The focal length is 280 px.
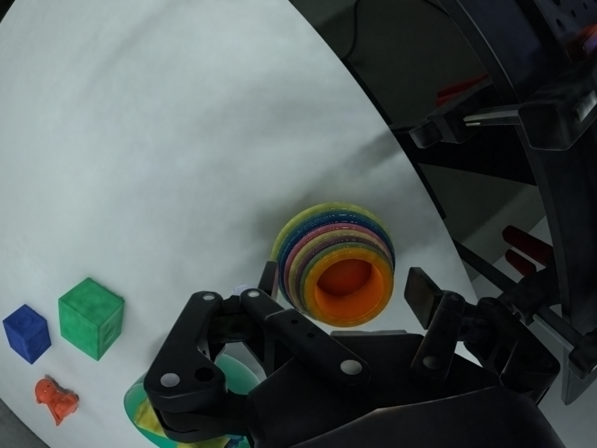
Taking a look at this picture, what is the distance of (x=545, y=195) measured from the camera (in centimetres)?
11.7

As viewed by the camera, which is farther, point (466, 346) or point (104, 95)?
point (104, 95)

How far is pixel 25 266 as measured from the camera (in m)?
0.242

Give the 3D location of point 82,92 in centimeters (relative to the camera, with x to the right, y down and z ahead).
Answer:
(-20.9, -12.7, 19.1)

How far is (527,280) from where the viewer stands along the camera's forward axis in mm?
194

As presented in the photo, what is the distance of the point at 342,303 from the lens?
17.3cm

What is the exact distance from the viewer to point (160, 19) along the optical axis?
0.177 meters

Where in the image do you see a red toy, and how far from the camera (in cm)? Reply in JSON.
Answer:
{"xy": [44, 388], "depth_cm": 27.0}

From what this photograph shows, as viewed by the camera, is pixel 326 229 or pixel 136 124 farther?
pixel 136 124

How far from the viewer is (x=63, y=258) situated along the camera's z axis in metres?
0.237

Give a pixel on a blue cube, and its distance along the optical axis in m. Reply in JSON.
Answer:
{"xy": [31, 326], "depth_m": 0.235}

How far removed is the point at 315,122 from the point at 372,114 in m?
0.046

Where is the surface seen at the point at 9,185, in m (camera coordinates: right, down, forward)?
(-0.367, -0.049, 0.213)

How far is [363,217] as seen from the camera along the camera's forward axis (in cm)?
16.9

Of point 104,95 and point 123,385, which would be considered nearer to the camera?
point 104,95

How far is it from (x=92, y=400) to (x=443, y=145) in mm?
690

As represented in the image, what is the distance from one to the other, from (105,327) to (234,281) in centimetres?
14.4

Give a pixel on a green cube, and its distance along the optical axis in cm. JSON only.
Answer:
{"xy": [97, 310], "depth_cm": 21.1}

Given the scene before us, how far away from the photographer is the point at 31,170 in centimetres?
21.0

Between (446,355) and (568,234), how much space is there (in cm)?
13.6

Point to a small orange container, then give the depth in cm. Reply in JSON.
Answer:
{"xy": [364, 275], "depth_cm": 17.8}
